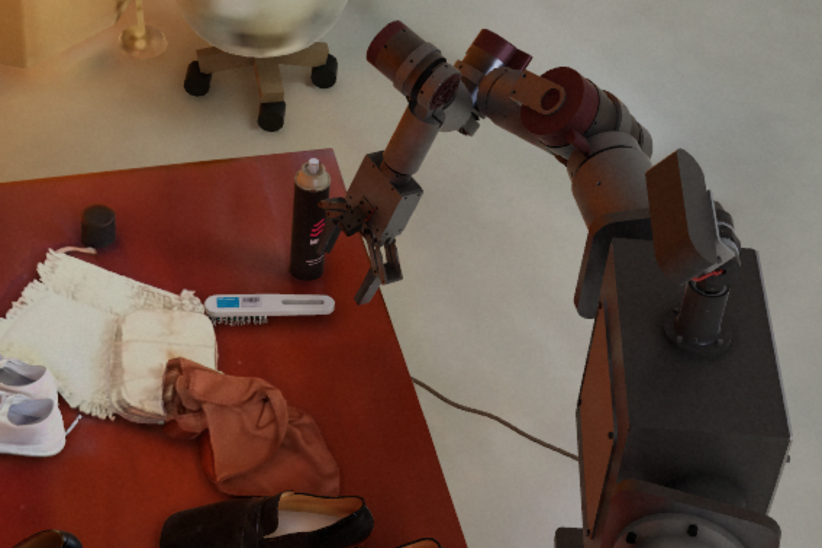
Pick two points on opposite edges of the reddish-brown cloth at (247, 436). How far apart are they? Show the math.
Actual size: about 22.4 cm
Endpoints: (166, 415), (334, 460)
Apparent size = sqrt((334 - 166)^2 + (460 - 415)^2) = 174 px
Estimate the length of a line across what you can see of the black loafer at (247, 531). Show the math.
Actual size: about 26.1 cm
Endpoints: (159, 539), (373, 521)
Apparent size = sqrt((373 - 159)^2 + (539 - 521)^2) = 215 px
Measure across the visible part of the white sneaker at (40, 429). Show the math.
Actual size: about 7.2 cm
Endpoints: (40, 398), (40, 456)
Apparent size = 456 - 398 = 58 px
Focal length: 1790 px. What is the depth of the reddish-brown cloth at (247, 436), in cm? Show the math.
Distance from the camera = focal length * actual size / apparent size = 1790 * 22.4 / 174 = 230.4 cm
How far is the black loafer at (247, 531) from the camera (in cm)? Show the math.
Distance from the camera = focal length * actual size / apparent size = 1790 * 26.1 / 215 = 217.3 cm
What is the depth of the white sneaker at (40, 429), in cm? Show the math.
Distance from the camera = focal length * actual size / apparent size = 1790 * 7.2 / 58 = 222.2 cm
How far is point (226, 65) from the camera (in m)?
4.07
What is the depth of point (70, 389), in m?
2.35
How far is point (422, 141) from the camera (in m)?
2.24
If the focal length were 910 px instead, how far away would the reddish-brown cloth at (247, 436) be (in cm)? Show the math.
Distance from the camera = focal length * actual size / apparent size = 910 * 22.4 / 174 = 117.1 cm
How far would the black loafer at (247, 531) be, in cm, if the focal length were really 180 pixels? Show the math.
Distance from the camera = focal length * actual size / apparent size = 180 * 26.1 / 215 = 21.9 cm
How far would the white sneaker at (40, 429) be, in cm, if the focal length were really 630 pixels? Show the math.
Distance from the camera = focal length * actual size / apparent size = 630 * 7.2 / 58 = 78.2 cm
